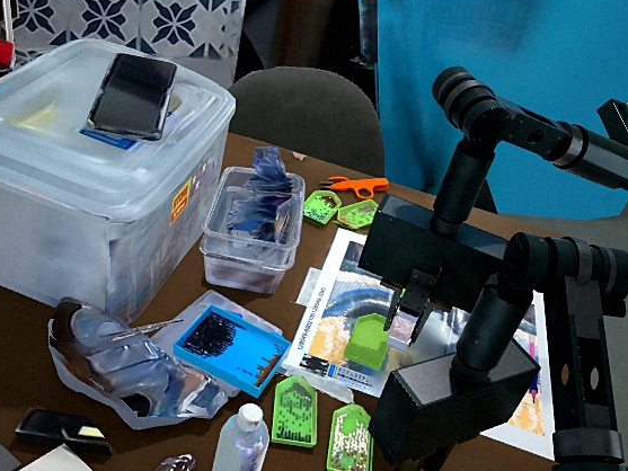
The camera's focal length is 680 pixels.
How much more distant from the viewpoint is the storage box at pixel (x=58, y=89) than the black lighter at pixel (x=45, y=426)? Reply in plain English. From the camera, the storage box at pixel (x=58, y=89) is more distant than the black lighter at pixel (x=45, y=426) by 16 centimetres.
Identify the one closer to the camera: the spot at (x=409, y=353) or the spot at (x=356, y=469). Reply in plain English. Of the spot at (x=409, y=353) and the spot at (x=356, y=469), the lower depth value goes to the spot at (x=356, y=469).
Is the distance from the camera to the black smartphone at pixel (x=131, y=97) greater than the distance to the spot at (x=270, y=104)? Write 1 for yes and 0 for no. 0
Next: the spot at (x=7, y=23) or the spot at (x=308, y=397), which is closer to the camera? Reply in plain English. In the depth comparison of the spot at (x=7, y=23) and the spot at (x=308, y=397), the closer one is the spot at (x=308, y=397).
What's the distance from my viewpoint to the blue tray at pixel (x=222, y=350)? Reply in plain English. From the viewpoint of this photo, the blue tray at pixel (x=222, y=350) is 77 centimetres away.
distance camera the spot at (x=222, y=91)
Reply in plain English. Relative to the camera, the spot at (x=222, y=91) sits at a depth of 89 centimetres.
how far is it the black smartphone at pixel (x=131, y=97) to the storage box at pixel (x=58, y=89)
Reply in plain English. The direct distance between the black smartphone at pixel (x=131, y=97) and the storage box at pixel (x=58, y=89) works out to 9 centimetres.
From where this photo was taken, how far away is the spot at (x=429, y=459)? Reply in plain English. From the lens, the spot at (x=429, y=459) is about 72 centimetres away.
